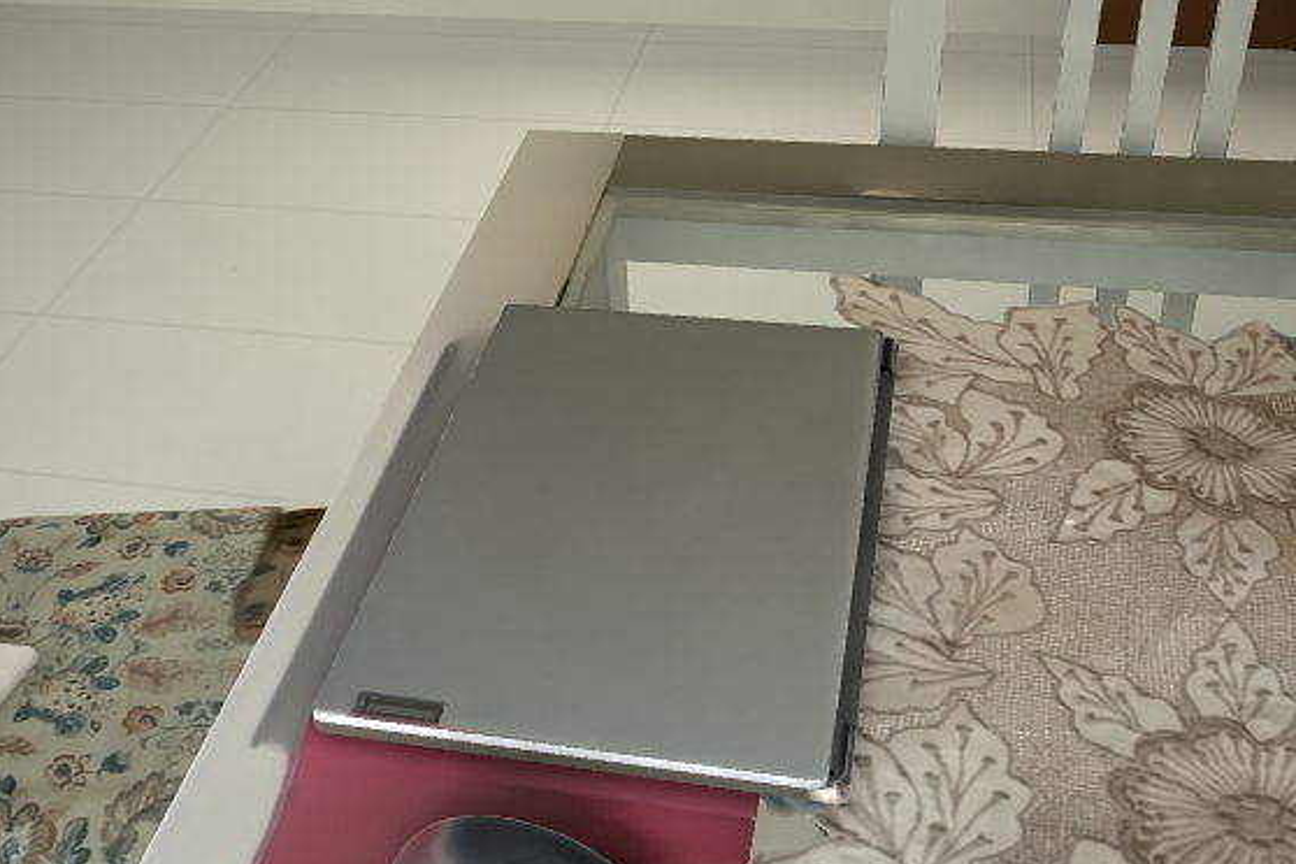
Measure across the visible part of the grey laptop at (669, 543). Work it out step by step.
Actual size ≈ 25.5 cm
Endpoints: (406, 511), (872, 569)
Size in the image = √((872 - 406)² + (569 - 511)²) = 470 px
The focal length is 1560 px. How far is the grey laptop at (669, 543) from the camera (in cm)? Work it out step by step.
Distance = focal length · actual size / size in the image = 1560 · 25.5 / 470 = 84.6 cm
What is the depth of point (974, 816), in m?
0.692
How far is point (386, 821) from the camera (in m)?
0.713
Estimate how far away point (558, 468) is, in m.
0.887
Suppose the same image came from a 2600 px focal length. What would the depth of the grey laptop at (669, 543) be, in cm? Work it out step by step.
Distance = focal length · actual size / size in the image = 2600 · 25.5 / 470 = 141.1 cm
